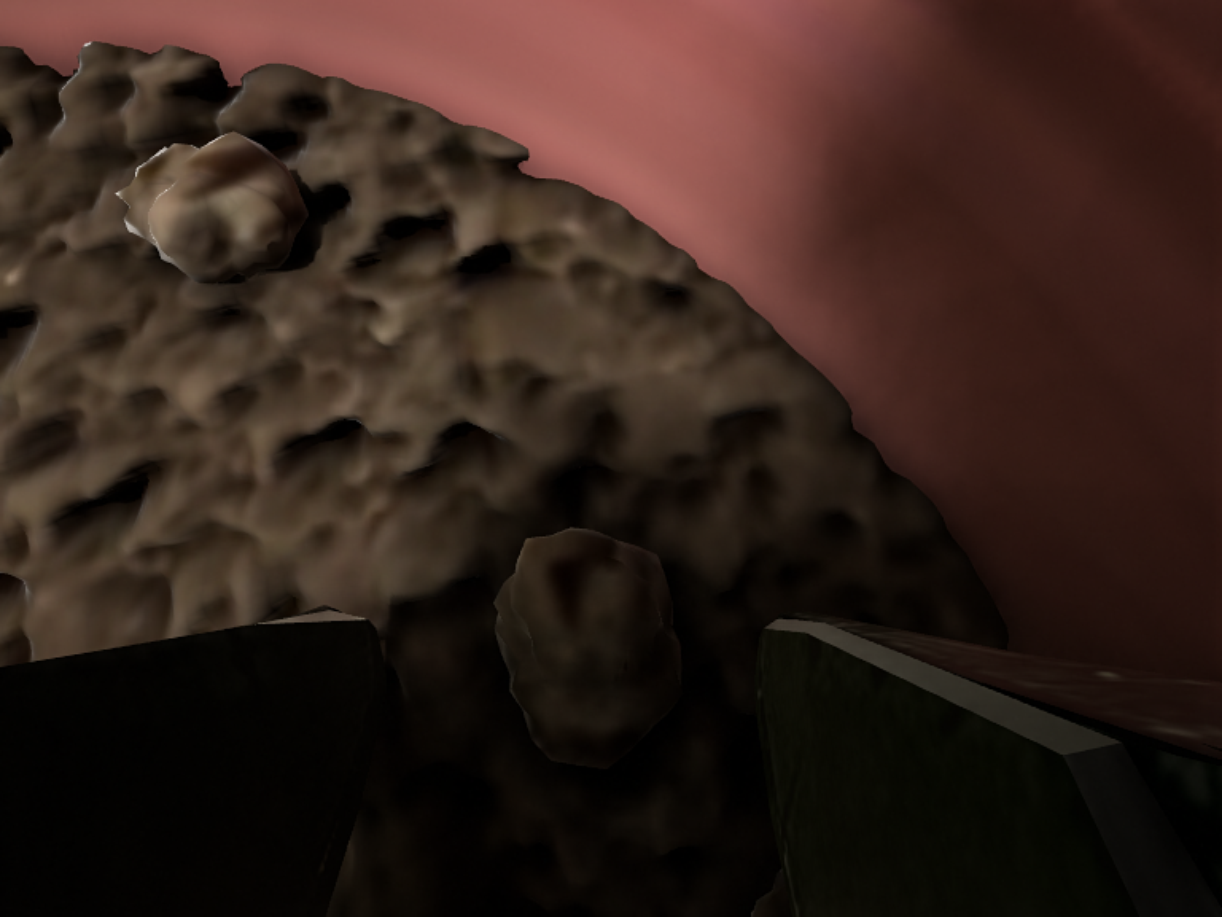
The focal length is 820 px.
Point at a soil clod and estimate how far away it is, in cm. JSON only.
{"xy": [619, 674], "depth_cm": 8.1}
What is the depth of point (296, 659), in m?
0.066
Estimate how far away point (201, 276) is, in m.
0.107
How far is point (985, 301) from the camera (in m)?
0.079
